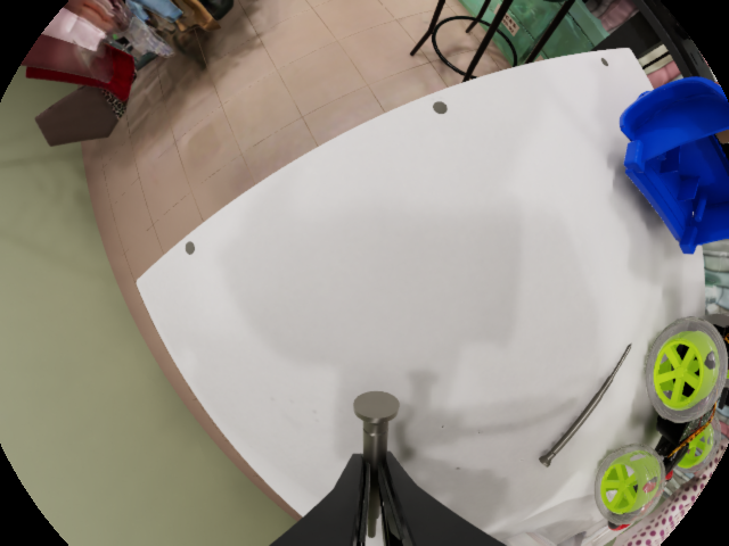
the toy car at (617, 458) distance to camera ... 11.2 centimeters
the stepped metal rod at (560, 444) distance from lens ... 12.5 centimeters
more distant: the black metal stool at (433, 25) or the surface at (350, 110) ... the surface at (350, 110)
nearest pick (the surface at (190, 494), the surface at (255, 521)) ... the surface at (190, 494)
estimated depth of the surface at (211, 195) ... 110.3 centimeters
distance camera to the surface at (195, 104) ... 104.3 centimeters
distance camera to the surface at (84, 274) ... 98.1 centimeters
